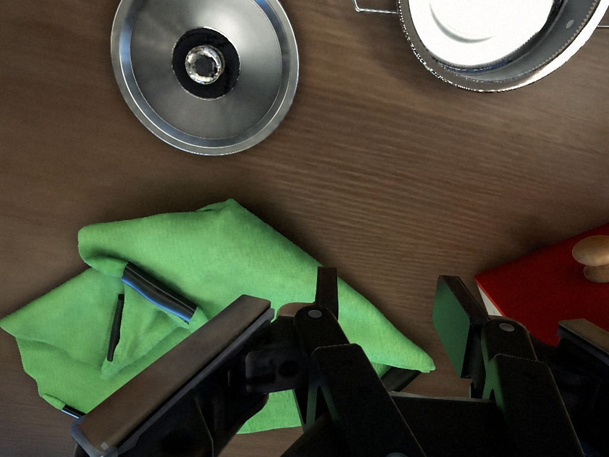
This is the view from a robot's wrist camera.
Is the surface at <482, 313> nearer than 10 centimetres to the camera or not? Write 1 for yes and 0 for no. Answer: 0
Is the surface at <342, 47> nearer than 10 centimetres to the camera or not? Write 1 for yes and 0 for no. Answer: 0
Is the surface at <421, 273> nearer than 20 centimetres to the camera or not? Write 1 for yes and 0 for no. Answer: 0
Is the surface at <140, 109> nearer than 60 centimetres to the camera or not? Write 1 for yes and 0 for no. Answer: 1
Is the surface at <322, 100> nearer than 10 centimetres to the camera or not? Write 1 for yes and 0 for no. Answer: 0
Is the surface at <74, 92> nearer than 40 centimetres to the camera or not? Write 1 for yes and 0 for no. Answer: 1
